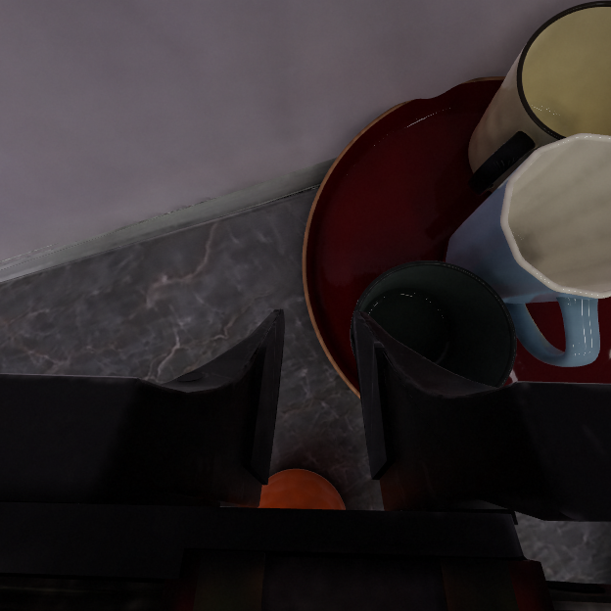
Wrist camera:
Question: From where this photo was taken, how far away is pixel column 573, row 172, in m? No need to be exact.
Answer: Roughly 0.18 m.

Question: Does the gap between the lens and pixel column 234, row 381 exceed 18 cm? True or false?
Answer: False.

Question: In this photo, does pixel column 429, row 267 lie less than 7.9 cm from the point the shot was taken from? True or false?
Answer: False.

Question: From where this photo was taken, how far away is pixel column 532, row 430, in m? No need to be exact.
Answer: I'd say 0.03 m.

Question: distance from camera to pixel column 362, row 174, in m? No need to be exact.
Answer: Close to 0.28 m.

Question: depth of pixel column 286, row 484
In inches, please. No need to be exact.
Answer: 9 in, roughly.

